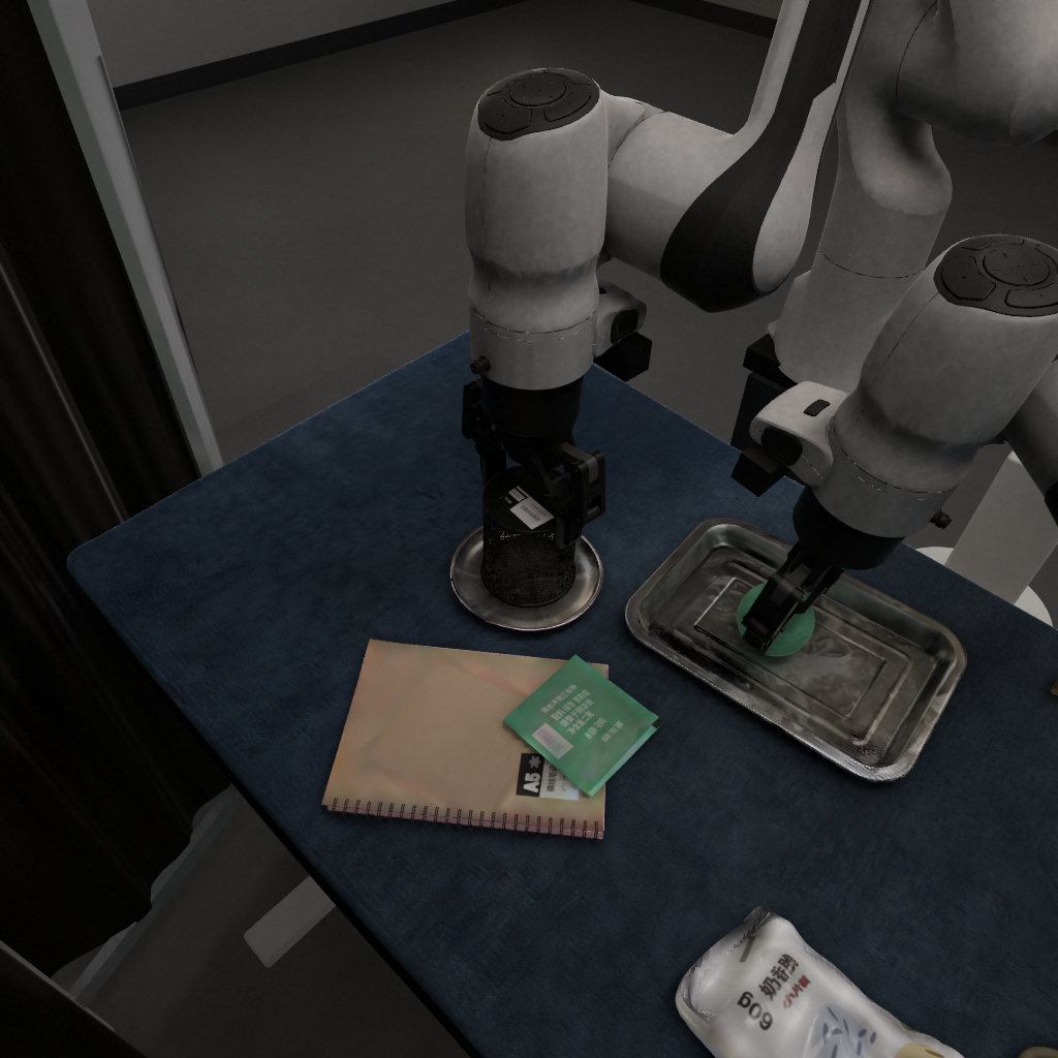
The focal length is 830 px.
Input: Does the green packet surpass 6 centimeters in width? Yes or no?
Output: Yes
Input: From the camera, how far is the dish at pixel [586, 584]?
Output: Approx. 75.6 centimeters
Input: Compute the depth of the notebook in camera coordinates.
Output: Approx. 62.0 centimeters
